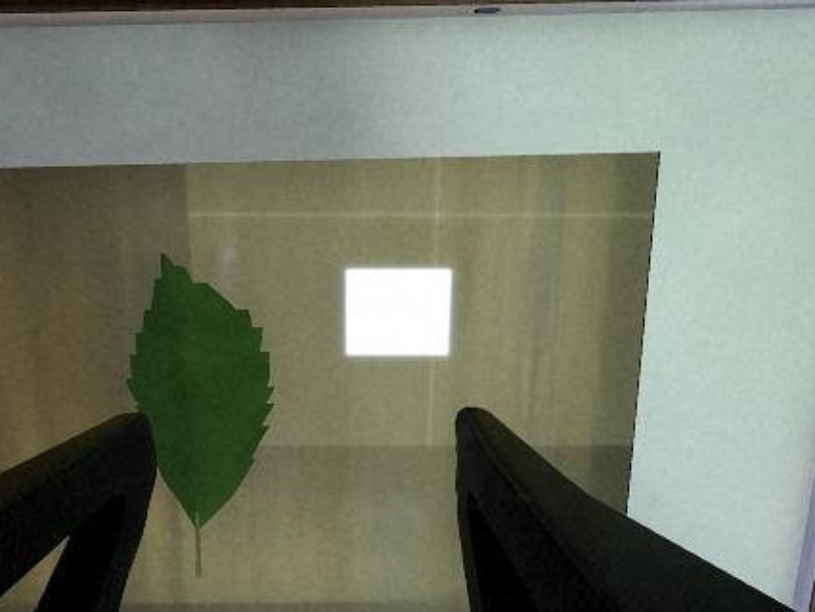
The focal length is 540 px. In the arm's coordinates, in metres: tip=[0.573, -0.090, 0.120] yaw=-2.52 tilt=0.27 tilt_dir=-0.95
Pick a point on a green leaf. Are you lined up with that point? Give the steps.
Green leaf: at (217, 371)
Spot straight below the gripper: (320, 361)
Offset right in the picture ≈ -0.026 m
Offset up in the picture ≈ 0.000 m
Picture right, in the arm's axes = (cos(yaw), sin(yaw)) = (cos(-2.52), sin(-2.52)) = (-0.813, -0.582)
Picture up, in the arm's axes = (-sin(yaw), cos(yaw)) = (0.582, -0.813)
Move = offset right * picture right + offset up * picture up = -0.026 * (-0.813, -0.582) + 0.000 * (0.582, -0.813) = (0.021, 0.015) m
Goal = tip + move = (0.573, -0.090) + (0.021, 0.015) = (0.594, -0.075) m
Distance to move = sqrt(0.021^2 + 0.015^2) = 0.026 m
Lined up (within 0.02 m)? 0.026 >= 0.02, so no
